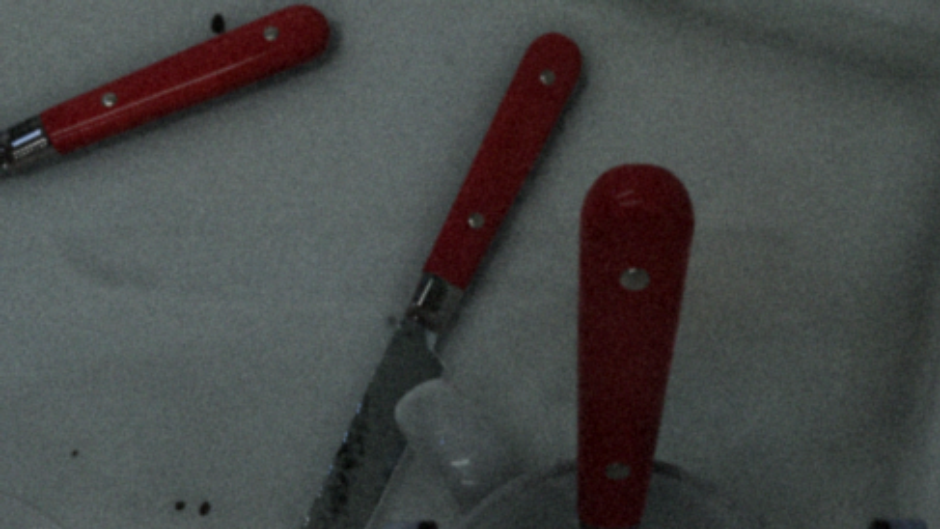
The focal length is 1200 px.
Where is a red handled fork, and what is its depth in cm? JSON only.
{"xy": [238, 49], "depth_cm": 35.6}
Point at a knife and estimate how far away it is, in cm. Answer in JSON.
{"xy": [527, 97], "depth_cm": 35.7}
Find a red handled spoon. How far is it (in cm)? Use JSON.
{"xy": [651, 230], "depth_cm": 18.3}
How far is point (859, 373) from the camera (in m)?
0.350
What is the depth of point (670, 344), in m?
0.204
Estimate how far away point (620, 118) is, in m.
0.369
